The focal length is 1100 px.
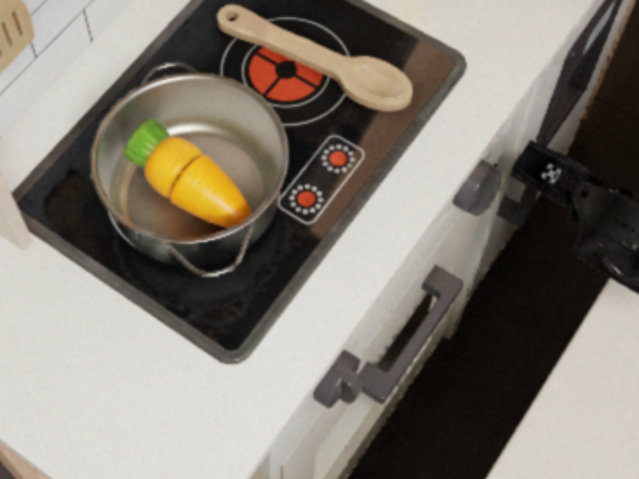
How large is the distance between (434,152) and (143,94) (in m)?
0.195

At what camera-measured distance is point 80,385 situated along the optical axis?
65.2 centimetres

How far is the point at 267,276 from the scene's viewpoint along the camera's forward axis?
0.682 metres

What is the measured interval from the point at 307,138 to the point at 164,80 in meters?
0.104

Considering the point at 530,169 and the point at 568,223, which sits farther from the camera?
the point at 568,223

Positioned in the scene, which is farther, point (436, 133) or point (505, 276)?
point (505, 276)

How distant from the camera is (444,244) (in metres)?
0.868

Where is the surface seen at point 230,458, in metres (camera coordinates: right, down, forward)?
(-0.051, 0.126, 0.635)

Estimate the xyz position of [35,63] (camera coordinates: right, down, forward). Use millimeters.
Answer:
(-188, -117, 717)

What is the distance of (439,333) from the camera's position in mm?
1173

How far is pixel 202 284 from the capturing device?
26.72 inches

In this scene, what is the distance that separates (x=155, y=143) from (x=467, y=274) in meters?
0.473

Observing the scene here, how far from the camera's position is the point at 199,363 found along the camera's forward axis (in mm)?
660

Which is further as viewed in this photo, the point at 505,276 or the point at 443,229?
the point at 505,276

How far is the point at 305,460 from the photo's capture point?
84.0 cm

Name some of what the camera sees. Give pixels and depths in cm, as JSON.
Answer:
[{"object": "wooden slotted spatula", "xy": [6, 23], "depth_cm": 62.6}, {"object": "wooden spoon", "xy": [369, 84], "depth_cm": 74.3}]

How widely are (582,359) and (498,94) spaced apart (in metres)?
0.198

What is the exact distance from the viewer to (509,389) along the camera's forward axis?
4.072 ft
